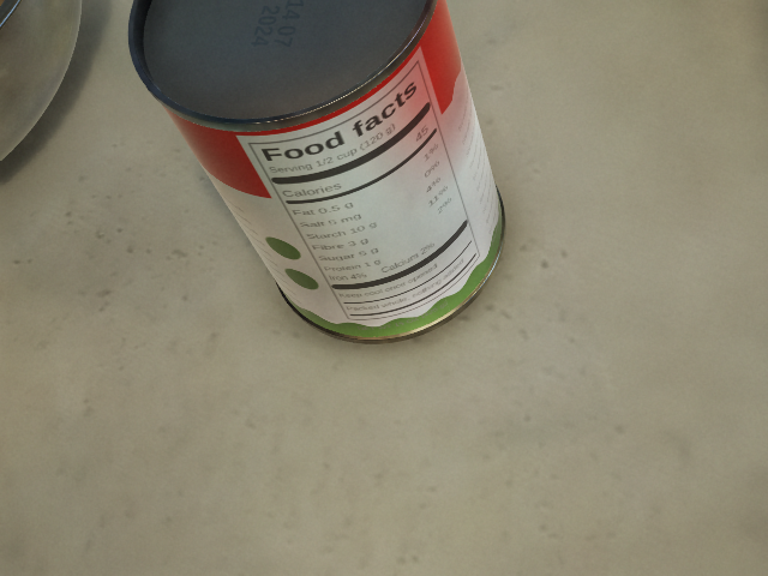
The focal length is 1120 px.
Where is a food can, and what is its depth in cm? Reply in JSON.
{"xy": [390, 155], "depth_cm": 26.8}
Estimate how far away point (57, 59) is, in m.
0.39
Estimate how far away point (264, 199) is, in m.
0.28
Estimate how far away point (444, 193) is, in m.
0.29
